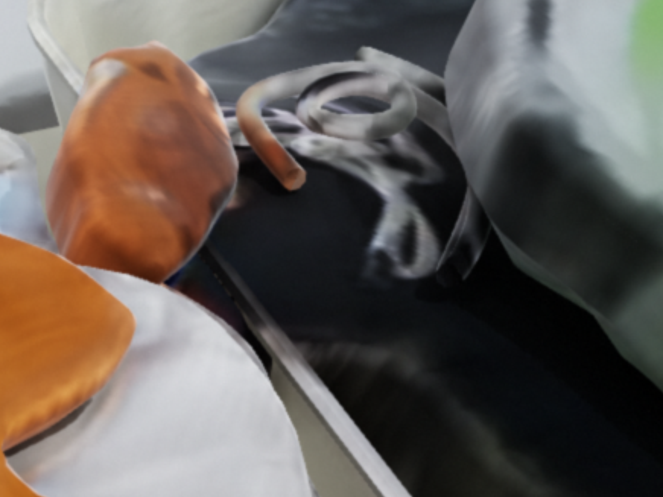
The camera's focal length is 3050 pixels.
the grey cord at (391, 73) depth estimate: 60.6 cm
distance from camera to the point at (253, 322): 54.9 cm
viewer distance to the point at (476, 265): 57.1 cm
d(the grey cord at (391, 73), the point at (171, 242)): 7.6 cm
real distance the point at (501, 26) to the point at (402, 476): 8.3 cm
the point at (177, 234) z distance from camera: 55.4 cm
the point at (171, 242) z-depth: 55.2 cm
